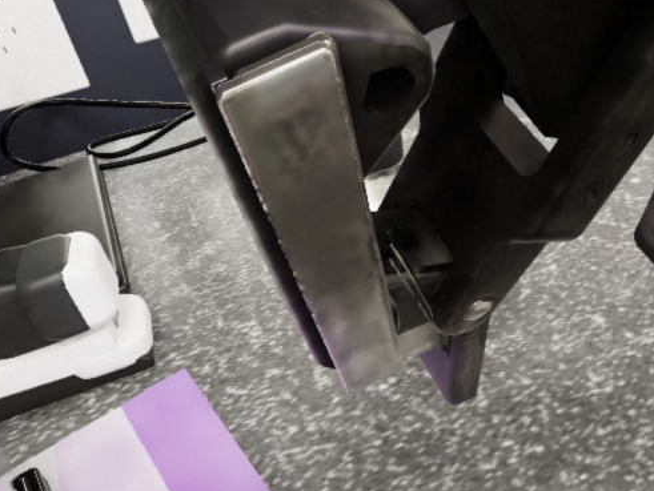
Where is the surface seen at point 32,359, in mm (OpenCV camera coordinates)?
(-127, 52, 306)

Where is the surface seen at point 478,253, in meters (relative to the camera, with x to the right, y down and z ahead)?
(0.023, 0.001, 0.094)

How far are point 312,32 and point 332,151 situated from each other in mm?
10

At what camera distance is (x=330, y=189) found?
0.211ft

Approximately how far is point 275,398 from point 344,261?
8.70 inches

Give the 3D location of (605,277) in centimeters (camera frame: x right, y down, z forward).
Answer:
(13.7, 1.6, 29.7)

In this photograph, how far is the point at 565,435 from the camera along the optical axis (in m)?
0.224

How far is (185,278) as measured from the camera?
39.1 centimetres

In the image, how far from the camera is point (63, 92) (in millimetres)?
610

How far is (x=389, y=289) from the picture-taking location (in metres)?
0.099

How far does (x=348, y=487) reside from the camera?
0.232 m

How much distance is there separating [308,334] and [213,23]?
4.5cm

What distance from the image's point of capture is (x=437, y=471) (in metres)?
0.227

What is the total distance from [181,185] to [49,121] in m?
0.177

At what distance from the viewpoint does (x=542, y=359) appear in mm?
260

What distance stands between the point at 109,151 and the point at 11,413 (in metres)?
0.348

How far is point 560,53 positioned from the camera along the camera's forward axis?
0.239 ft
